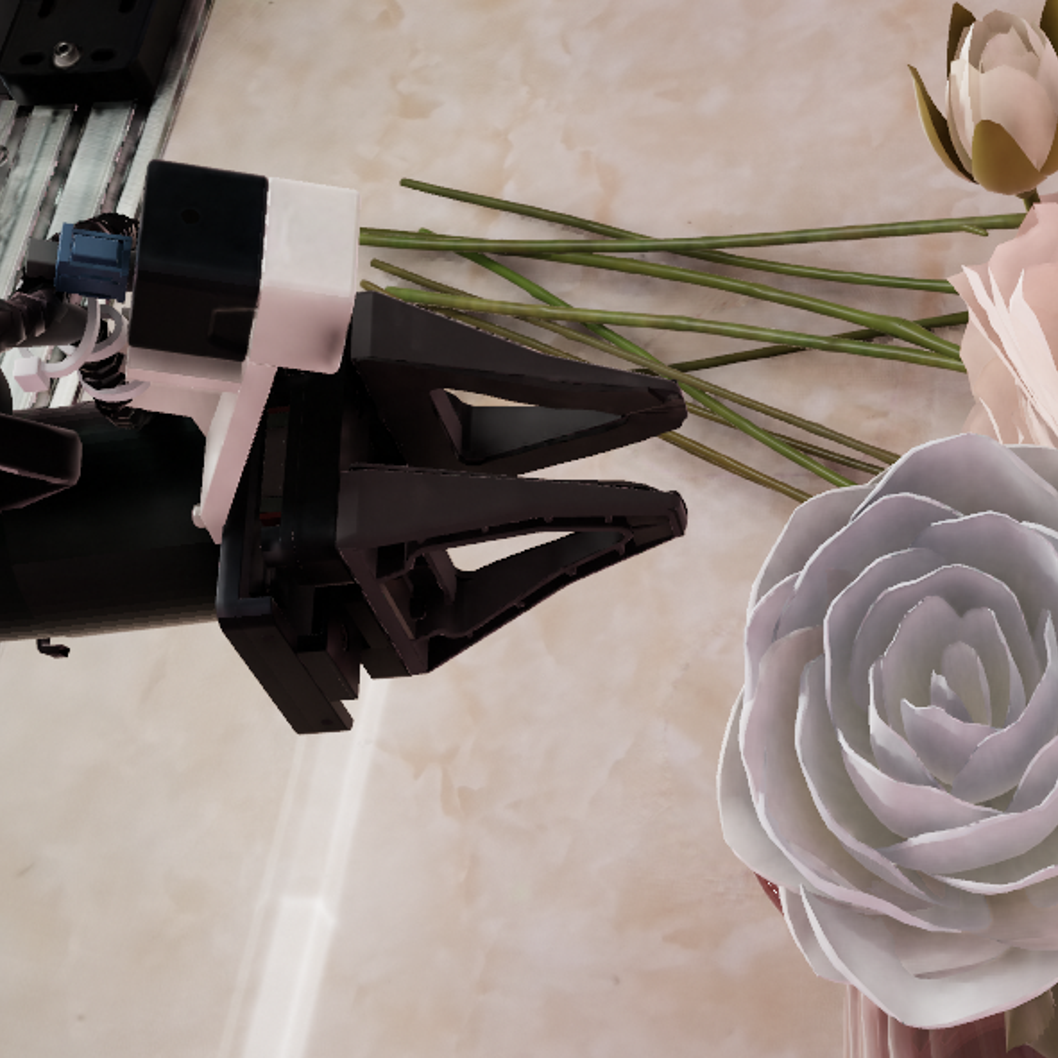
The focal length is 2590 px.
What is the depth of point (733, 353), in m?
1.012
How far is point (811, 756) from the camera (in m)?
0.371
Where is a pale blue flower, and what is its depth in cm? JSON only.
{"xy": [917, 659], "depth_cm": 38.1}
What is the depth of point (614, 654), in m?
0.952
